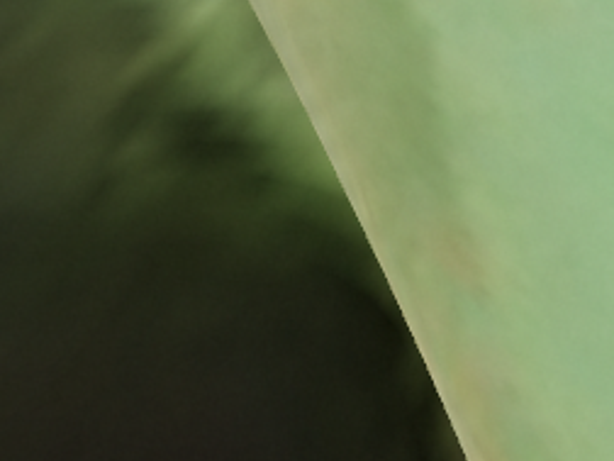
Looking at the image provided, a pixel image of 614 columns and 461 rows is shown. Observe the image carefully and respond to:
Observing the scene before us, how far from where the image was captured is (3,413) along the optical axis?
27.8 cm

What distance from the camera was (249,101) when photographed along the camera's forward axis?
0.969 ft

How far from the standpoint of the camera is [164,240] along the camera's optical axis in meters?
0.29

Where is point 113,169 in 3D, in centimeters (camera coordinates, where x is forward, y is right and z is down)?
(28.5, -1.5, -0.5)

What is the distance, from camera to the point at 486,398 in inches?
10.93

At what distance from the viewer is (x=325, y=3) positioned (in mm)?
285

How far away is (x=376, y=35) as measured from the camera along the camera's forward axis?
283 millimetres

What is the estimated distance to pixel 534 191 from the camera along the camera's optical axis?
277 millimetres

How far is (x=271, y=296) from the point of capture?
11.61 inches

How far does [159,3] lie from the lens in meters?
0.29
